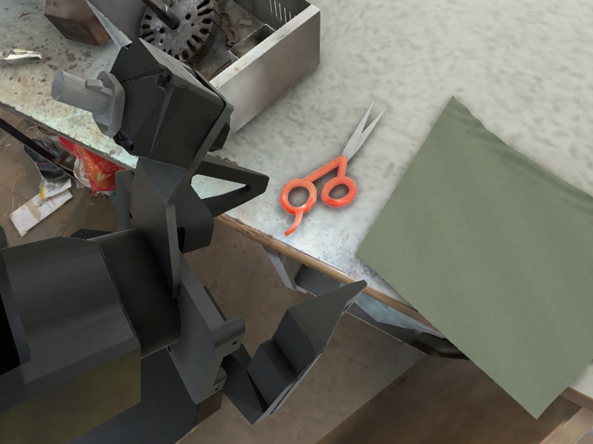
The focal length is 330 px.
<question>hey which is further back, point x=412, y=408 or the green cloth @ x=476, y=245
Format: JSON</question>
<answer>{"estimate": "point x=412, y=408"}</answer>
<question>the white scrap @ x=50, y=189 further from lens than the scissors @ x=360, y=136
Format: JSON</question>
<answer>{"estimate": true}</answer>
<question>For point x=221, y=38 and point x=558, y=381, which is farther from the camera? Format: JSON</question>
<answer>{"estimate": "point x=221, y=38"}</answer>
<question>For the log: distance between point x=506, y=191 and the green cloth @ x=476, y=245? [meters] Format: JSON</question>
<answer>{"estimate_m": 0.068}</answer>
